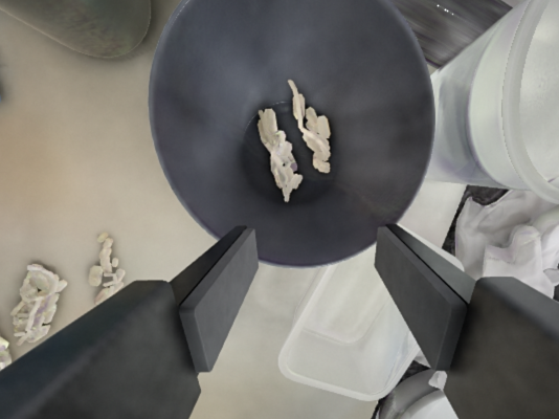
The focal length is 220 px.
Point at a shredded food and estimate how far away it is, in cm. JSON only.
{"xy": [273, 134], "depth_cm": 17.3}
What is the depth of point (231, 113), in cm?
15.9
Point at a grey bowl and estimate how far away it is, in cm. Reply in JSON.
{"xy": [293, 37], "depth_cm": 13.3}
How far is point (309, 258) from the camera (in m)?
0.135
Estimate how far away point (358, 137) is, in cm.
17.6
